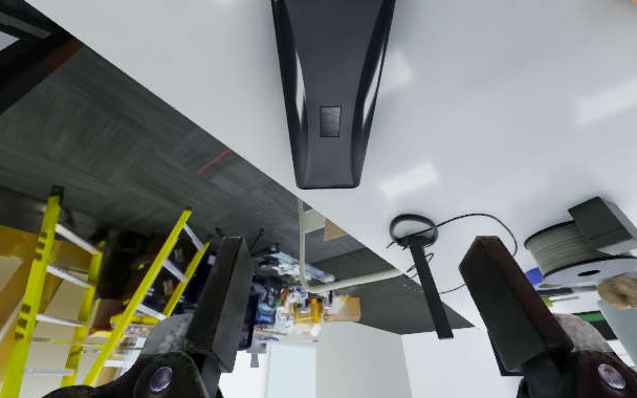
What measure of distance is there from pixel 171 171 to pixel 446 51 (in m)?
1.973

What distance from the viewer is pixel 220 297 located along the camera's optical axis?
0.236ft

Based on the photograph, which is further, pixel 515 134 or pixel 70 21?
pixel 515 134

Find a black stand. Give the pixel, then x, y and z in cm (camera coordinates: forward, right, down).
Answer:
(442,334), at (22.3, 11.3, 12.3)

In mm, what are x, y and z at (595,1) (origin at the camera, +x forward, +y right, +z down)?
(117, 132, -94)

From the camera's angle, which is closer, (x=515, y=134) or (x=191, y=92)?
(x=191, y=92)

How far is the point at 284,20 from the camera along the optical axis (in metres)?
0.099

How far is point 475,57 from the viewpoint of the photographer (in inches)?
5.40

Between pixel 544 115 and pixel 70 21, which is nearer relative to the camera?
pixel 70 21

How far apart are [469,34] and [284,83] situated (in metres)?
0.100

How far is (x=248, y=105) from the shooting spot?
0.161 metres

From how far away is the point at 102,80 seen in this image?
1.237m

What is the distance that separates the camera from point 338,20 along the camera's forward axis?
0.325 feet

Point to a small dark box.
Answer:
(596, 217)

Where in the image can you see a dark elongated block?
[336, 72]

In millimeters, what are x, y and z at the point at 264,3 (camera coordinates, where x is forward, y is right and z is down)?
(118, -25, -92)

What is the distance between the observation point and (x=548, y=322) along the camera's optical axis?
0.212 ft

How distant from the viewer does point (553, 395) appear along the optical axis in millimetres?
61

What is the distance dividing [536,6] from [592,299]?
31.77 inches

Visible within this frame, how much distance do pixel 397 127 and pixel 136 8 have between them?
0.157 m
